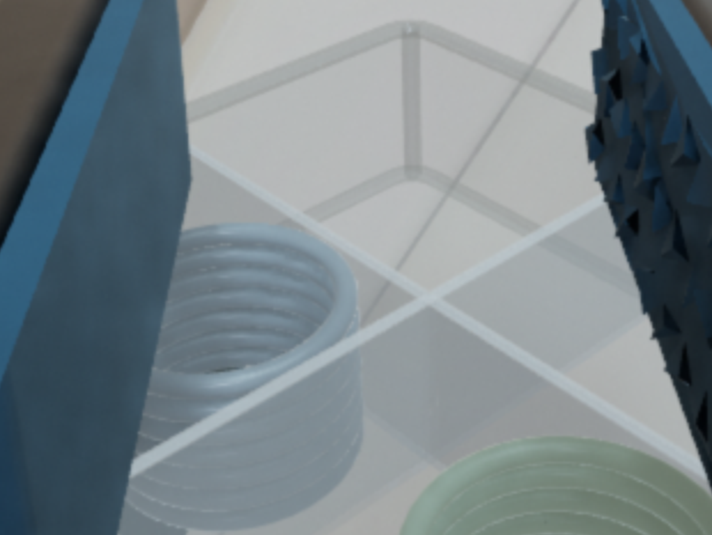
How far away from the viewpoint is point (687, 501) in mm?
80

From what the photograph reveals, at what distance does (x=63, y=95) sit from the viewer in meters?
0.070

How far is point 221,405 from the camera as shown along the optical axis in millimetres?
92

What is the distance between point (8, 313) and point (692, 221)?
37 millimetres

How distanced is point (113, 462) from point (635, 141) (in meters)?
0.037

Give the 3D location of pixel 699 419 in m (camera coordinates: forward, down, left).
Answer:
(0.068, 0.008, -0.018)

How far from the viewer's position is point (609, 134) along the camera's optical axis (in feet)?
0.304

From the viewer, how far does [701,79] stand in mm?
69

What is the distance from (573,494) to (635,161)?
22mm

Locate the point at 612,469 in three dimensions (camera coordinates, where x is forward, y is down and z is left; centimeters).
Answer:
(8.4, 1.3, -1.6)

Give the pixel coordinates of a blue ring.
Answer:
[214, 384]

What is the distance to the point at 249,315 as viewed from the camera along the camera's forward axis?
111mm

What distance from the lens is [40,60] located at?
7.1cm

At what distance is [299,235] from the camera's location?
0.104 meters
